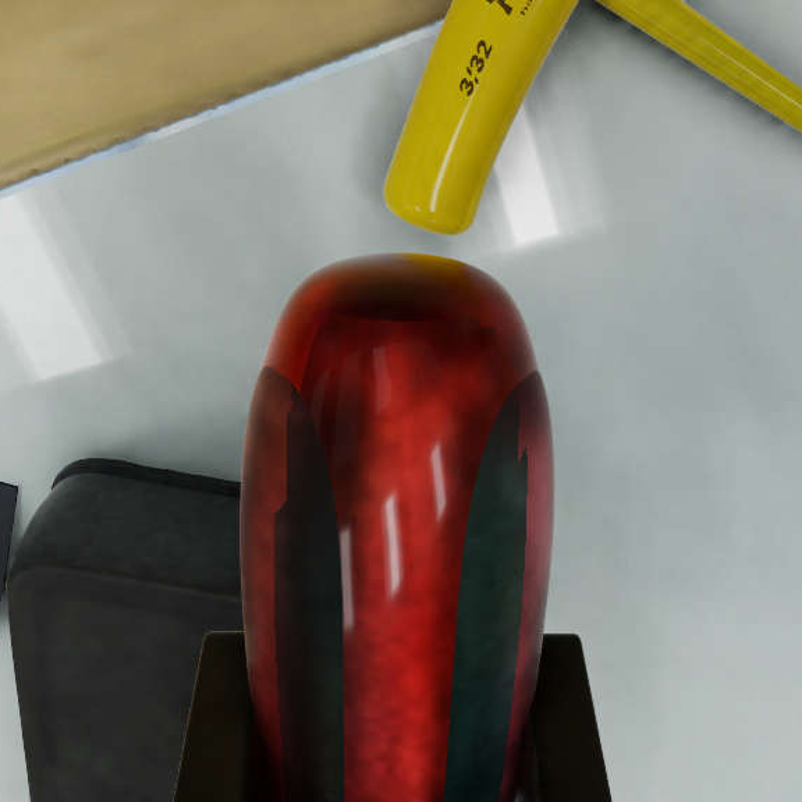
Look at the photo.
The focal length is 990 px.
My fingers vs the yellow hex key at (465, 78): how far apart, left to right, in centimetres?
0.9 cm right.
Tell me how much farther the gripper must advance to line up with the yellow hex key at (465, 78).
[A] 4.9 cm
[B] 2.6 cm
[A]
